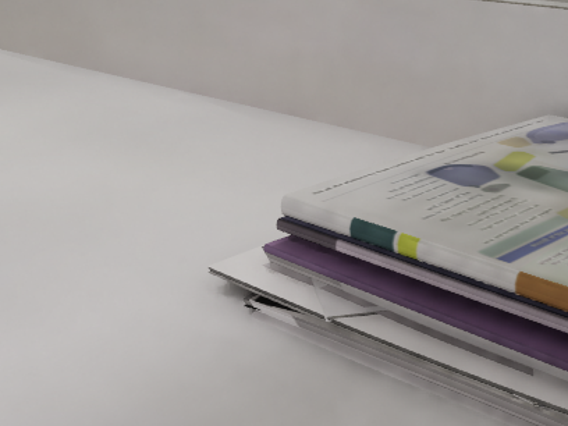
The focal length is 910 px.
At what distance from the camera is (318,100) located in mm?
681

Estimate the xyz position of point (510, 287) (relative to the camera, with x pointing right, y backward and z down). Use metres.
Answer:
(0.078, -0.312, 0.026)

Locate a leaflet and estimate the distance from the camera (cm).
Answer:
(334,311), 35.2 cm

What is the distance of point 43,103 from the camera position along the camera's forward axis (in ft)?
2.443

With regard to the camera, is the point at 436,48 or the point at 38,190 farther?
the point at 436,48

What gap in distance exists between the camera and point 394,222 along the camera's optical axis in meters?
0.357

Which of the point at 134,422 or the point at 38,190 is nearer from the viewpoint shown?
the point at 134,422

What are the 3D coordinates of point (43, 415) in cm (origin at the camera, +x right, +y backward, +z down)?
(-8.1, -31.2, 6.8)

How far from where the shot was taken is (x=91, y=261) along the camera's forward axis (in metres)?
0.437

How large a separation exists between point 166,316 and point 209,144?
265mm

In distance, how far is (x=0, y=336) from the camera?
1.202 feet

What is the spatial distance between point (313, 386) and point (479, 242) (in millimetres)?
81

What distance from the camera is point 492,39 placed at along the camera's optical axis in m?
0.565

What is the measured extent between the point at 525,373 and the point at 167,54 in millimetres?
554

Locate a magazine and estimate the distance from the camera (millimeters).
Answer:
(428, 351), 321 millimeters

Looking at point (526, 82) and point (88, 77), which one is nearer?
point (526, 82)

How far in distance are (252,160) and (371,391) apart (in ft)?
0.953

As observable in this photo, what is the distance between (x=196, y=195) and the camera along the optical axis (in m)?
0.527

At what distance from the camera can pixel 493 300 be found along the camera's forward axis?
0.316 m
